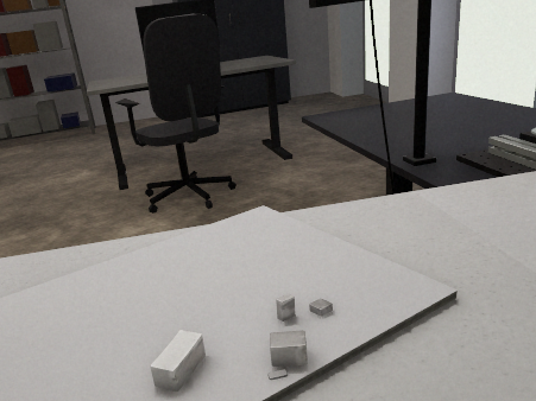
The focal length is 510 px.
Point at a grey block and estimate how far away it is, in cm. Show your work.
Position in the image: (283, 347)
Edges: (269, 350), (306, 347)
Size in the image = sqrt((306 - 269)**2 + (350 - 347)**2) = 37 px
Actual size ~ 2.6 cm
Depth = focal length * actual size / size in the image = 510 * 2.6 / 37 = 35.8 cm
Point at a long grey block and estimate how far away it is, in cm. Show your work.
Position in the image: (188, 358)
Edges: (158, 386), (199, 333)
Size in the image = sqrt((199 - 158)**2 + (386 - 333)**2) = 67 px
Actual size ~ 4.9 cm
Depth = focal length * actual size / size in the image = 510 * 4.9 / 67 = 37.3 cm
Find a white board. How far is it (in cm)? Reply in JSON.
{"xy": [23, 363], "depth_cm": 41.1}
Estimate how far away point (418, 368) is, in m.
0.363
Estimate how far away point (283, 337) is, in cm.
37.2
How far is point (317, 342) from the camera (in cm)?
39.1
